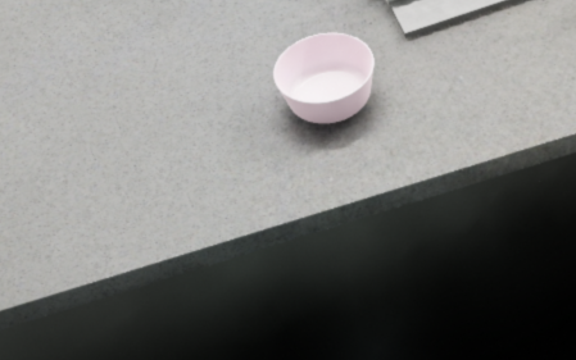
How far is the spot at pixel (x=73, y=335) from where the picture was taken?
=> 3.9 metres
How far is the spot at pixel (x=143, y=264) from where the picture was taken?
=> 3.8 metres
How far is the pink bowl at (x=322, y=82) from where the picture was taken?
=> 4.0 metres
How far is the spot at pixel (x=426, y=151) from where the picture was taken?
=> 3.9 metres
